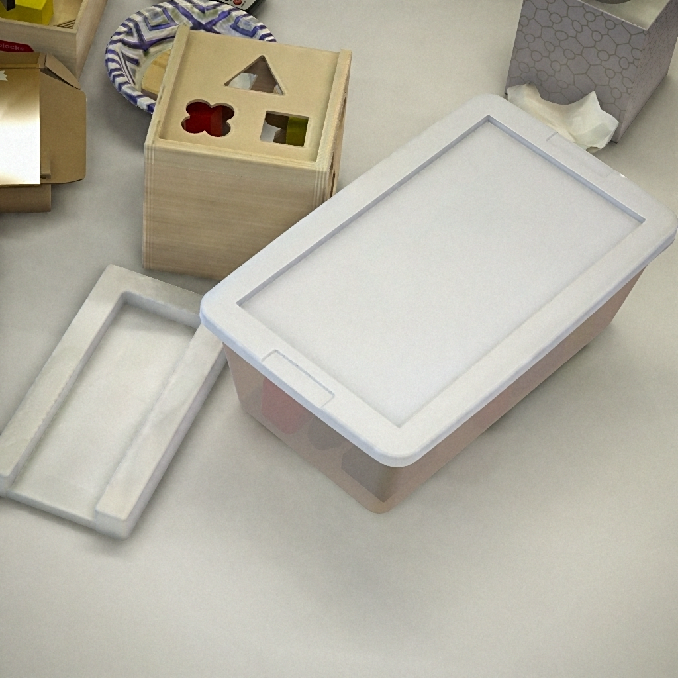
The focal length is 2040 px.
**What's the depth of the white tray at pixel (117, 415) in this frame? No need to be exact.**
1.5 m

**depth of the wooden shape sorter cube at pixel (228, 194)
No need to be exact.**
1.6 m

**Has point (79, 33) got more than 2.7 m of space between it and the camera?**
no

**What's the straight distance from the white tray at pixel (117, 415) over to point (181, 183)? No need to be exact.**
0.2 m

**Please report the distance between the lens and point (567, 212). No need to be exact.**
1.6 m

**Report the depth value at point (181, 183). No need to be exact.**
1.6 m

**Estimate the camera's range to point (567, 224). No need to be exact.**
1.5 m

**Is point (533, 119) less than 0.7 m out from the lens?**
no

